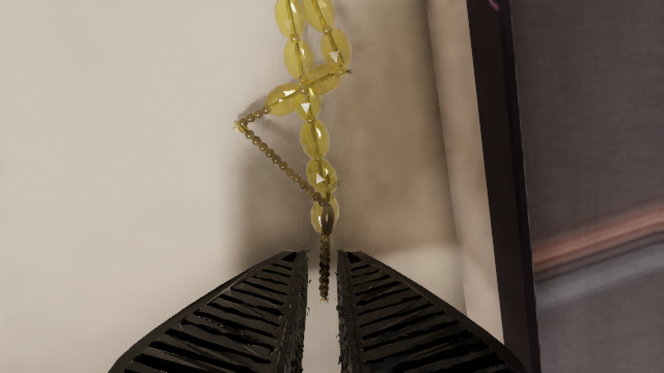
1. What depth does the camera see the yellow bead necklace at column 295, row 52 at? Give it in metres.
about 0.124 m
2. How far is pixel column 646, row 167 from me, looking through this camera? Give it in metres.
about 0.162 m
3. Can you tell how far pixel column 566, row 332 is from the camera? Give it in metres.
about 0.175 m
4. Where along the depth axis is pixel column 157, row 332, counting from the camera? Give it in metres.
about 0.108 m
5. Pixel column 530, row 326 — depth? Give it in metres.
about 0.132 m
6. Which one is less deep in the scene, pixel column 110, row 41 or pixel column 631, row 115?
pixel column 110, row 41
7. How far away does pixel column 360, row 239 sit from the point where this was shot? Give it in metres.
about 0.150 m
8. In three-dimensional space, how far apart are pixel column 157, row 332 and the yellow bead necklace at column 295, row 52? Give it in metres.
about 0.057 m
